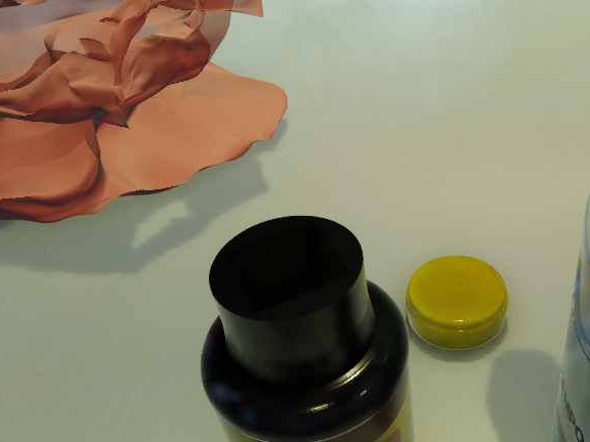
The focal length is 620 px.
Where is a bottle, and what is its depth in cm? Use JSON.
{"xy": [294, 361], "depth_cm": 12.8}
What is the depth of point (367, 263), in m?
0.287
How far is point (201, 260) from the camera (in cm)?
29.8
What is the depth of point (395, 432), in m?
0.149
